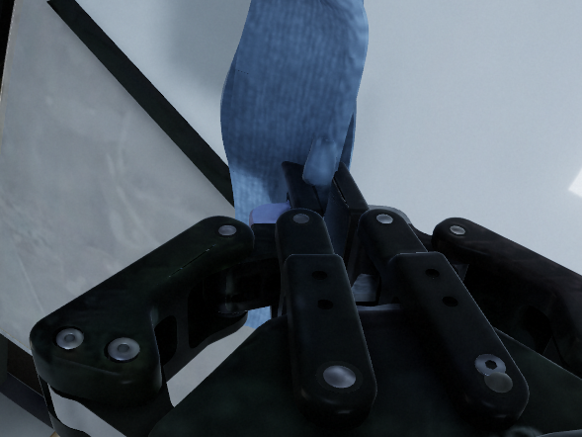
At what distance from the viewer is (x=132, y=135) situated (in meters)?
0.405

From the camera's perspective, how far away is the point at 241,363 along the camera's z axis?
3.35 inches

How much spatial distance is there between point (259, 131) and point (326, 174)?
2.6 cm

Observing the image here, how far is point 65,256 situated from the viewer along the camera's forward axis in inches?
19.32

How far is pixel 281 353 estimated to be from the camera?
88mm

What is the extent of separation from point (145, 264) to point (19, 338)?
593mm

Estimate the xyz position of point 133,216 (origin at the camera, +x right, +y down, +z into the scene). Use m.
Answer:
(-0.138, -0.001, 0.442)

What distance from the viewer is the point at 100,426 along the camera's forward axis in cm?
7.9

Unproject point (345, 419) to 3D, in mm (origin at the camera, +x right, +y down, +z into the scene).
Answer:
(8, 29, 72)

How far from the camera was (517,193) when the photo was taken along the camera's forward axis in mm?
334

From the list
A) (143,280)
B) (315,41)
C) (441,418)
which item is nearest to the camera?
(441,418)

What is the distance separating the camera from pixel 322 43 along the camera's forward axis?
14.3 cm

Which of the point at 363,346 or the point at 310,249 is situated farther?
the point at 310,249

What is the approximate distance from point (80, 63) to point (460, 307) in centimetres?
38.5

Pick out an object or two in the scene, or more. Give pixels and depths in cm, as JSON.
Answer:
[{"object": "blue towel", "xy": [275, 91], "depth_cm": 15.1}]

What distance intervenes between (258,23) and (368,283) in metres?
0.083

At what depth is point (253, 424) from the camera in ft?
0.242

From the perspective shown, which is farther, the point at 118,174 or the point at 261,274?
the point at 118,174
